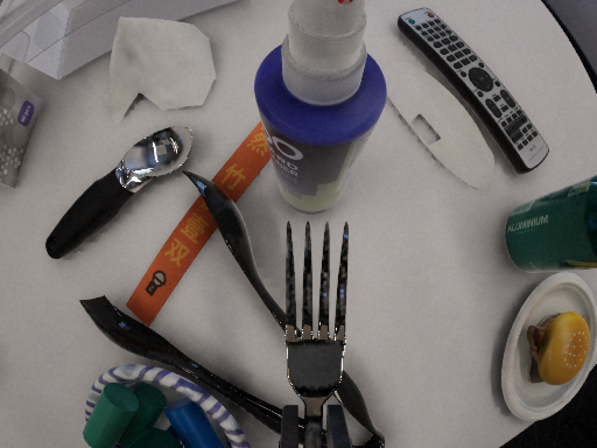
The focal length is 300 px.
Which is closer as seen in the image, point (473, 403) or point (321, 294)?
point (321, 294)

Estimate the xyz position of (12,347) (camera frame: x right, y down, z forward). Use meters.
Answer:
(-0.333, 0.143, 0.215)

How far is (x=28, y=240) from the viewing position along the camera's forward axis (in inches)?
9.19

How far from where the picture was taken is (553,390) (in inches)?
7.89

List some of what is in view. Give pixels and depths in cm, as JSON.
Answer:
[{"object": "small metal utensil", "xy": [318, 373], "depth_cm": 10.7}, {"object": "crumpled tissue", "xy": [170, 71], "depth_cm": 23.0}, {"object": "green cylinder", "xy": [105, 431], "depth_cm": 15.2}, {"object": "remote control", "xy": [522, 134], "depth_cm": 22.1}, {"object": "toy bun", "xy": [562, 334], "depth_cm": 18.0}, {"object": "spray bottle", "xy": [309, 91], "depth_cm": 8.9}]

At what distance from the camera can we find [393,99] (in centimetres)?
24.7

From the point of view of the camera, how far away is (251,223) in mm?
234

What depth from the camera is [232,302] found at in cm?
22.5

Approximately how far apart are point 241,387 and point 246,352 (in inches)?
1.23

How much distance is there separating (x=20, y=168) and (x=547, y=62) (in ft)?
2.24

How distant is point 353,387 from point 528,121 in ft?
0.95

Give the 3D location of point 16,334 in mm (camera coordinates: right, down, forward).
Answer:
(-319, 125, 217)

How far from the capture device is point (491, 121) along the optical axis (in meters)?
0.23

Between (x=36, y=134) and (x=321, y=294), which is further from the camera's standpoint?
(x=36, y=134)

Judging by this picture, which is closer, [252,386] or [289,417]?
[289,417]

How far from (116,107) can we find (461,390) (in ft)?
1.37

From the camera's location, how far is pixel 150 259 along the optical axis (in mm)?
230

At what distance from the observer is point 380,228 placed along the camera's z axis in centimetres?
23.3
